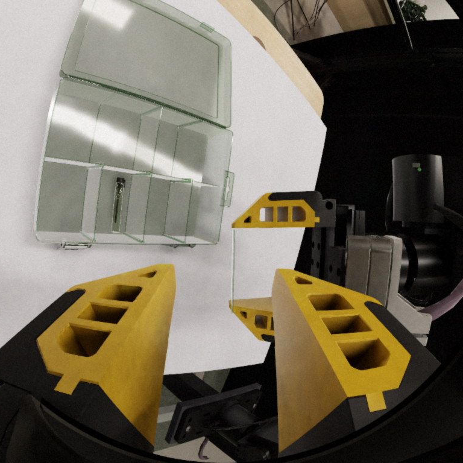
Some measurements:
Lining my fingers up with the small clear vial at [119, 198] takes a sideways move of 0.10 m left.
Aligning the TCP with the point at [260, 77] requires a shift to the right.
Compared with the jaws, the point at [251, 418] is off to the right.
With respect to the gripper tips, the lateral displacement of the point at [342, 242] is 0.10 m right.
